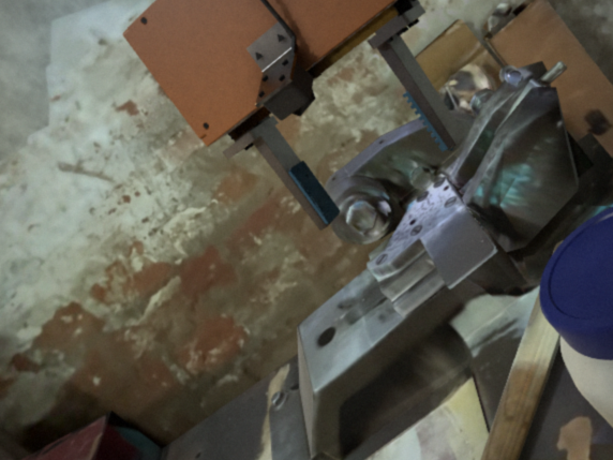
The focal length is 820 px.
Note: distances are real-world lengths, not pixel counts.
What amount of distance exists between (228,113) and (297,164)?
56 millimetres

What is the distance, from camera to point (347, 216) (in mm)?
737

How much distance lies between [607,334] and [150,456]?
78.6 centimetres

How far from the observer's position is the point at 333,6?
1.476 ft

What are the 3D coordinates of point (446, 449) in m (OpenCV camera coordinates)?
(0.115, 0.180, 0.668)

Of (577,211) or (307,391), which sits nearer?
(577,211)

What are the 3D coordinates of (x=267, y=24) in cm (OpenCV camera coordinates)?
(-2.2, -11.8, 46.8)

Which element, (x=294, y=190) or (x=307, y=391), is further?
(x=307, y=391)

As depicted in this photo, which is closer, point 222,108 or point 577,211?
point 222,108

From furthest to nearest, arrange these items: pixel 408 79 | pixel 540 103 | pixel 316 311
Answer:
pixel 316 311
pixel 540 103
pixel 408 79

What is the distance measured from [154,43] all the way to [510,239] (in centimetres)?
35.6

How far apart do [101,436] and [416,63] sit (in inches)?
27.31

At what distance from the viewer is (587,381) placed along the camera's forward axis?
1.284 feet

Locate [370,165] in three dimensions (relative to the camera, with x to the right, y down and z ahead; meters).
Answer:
(0.059, -0.060, 0.758)

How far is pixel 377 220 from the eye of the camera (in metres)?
0.743

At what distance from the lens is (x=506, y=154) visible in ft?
2.195

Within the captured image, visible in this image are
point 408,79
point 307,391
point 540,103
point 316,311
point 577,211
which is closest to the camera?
point 408,79

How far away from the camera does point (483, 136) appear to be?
731mm

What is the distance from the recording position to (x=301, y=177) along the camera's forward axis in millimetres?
517

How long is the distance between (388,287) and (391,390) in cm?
10.2

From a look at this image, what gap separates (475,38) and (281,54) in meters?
0.636

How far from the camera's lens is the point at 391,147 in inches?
29.65

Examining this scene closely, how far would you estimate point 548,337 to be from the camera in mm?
620
